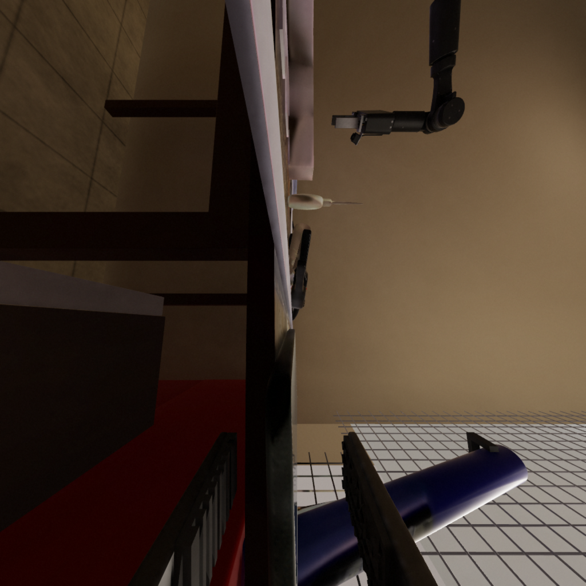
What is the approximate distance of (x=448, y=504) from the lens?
34.2cm

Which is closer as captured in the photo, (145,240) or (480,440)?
(145,240)

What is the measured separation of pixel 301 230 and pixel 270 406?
11.71 inches

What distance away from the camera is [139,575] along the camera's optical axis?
0.042m

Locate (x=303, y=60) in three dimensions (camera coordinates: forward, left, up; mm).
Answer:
(349, -18, 408)

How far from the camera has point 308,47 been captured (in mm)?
348

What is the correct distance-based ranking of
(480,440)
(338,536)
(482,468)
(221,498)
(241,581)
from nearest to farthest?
(221,498), (241,581), (338,536), (482,468), (480,440)

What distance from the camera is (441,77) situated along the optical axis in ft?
1.685

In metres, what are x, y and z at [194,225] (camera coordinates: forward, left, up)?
(0.253, 0.125, 0.085)

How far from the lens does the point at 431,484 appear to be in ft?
1.170

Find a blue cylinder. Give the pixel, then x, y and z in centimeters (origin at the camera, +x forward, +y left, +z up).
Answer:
[469, 480], at (38.1, -33.8, -35.9)

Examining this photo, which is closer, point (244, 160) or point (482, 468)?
point (244, 160)

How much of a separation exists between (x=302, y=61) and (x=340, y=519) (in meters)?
0.737

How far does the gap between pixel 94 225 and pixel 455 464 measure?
2.455ft

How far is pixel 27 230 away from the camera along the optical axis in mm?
251

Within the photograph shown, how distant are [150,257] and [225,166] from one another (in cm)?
16.3

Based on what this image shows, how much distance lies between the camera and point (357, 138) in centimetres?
61.5

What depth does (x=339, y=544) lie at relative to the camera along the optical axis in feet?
0.867
